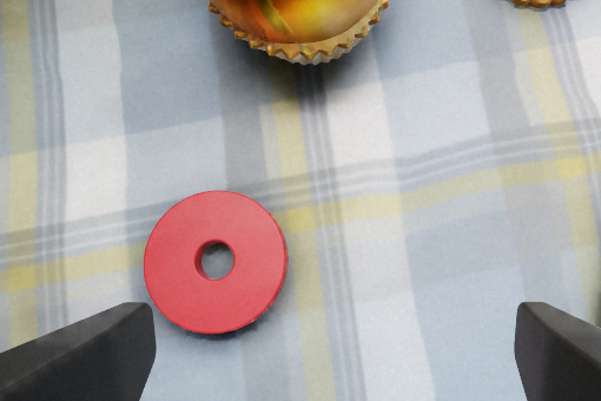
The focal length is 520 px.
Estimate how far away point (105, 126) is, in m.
0.179
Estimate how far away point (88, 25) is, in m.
0.186
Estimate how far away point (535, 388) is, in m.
0.078
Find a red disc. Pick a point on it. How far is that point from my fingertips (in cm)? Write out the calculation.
Where the fingertips would meet: at (335, 332), depth ≈ 8.9 cm
Red disc: at (174, 262), depth ≈ 16.1 cm
Ahead = object depth − fingertip depth = 16.1 − 8.9 = 7.2 cm
Right of the fingertips ≈ -5.3 cm
Down from the fingertips ≈ 0.0 cm
Distance = √(ahead² + right² + down²) = √(7.2² + (-5.3)² + 0.0²) = 8.9 cm
